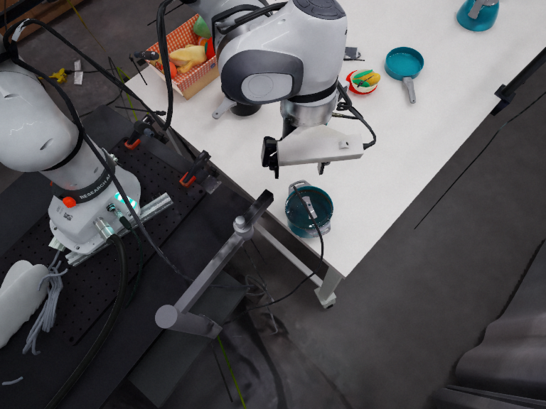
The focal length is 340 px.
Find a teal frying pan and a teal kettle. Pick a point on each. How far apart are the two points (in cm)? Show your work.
Teal frying pan: pixel (407, 64), depth: about 106.6 cm
Teal kettle: pixel (468, 13), depth: about 107.6 cm
Difference in the image plane: about 25.5 cm
Depth difference = 107.6 - 106.6 = 1.0 cm
Distance = sqrt(difference in the image plane^2 + depth difference^2) = sqrt(25.5^2 + 1.0^2) = 25.5 cm
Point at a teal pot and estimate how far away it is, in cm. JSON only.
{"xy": [304, 185], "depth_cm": 83.2}
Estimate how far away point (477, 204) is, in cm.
167.4
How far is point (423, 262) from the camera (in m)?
1.579
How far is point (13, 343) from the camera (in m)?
0.761
